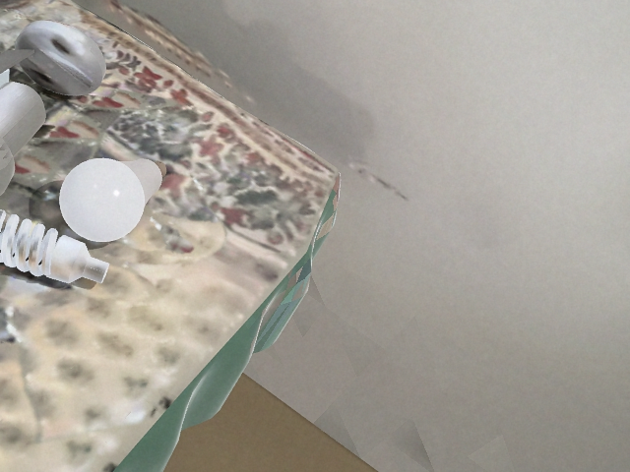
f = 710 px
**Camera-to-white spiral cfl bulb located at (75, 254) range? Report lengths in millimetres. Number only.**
707

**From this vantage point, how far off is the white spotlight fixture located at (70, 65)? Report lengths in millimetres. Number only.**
827

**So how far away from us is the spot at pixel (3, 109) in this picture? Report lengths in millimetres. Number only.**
746

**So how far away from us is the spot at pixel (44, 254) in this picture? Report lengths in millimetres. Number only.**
697

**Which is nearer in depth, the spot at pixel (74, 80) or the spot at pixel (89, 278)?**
spot at pixel (89, 278)

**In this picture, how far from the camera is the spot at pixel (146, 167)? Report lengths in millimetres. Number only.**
799

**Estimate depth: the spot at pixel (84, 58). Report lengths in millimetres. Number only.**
815

